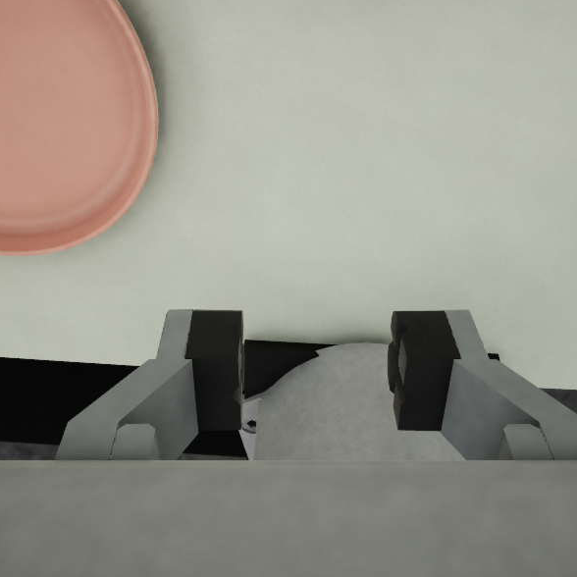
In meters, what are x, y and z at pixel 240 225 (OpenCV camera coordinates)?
(-0.028, -0.038, 0.413)

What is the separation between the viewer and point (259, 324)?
18.26 inches

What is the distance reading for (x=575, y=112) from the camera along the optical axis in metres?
0.356

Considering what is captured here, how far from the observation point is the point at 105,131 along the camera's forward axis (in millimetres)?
373

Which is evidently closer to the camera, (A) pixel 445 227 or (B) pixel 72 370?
(A) pixel 445 227

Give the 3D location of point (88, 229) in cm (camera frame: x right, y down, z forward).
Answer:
(-11.6, -3.4, 40.1)

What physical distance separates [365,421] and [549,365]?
0.460 feet

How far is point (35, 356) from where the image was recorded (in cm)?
49.8

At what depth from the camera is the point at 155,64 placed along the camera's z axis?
35.3 cm

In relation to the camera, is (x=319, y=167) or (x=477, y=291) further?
(x=477, y=291)

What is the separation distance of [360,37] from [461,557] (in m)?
0.301

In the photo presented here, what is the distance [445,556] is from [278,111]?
313mm

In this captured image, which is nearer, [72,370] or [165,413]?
[165,413]

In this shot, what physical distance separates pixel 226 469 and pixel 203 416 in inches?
1.59

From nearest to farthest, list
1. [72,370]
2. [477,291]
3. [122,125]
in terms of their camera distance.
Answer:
1. [122,125]
2. [477,291]
3. [72,370]

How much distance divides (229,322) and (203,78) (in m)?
0.255

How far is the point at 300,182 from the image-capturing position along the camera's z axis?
0.392 metres

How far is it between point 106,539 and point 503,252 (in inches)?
14.52

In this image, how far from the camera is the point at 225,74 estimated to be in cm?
35.4

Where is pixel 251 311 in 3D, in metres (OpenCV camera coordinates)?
(-0.024, 0.015, 0.457)

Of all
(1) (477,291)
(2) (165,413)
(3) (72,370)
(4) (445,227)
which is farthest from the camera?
(3) (72,370)

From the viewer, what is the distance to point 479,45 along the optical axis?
337mm

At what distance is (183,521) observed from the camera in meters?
0.082
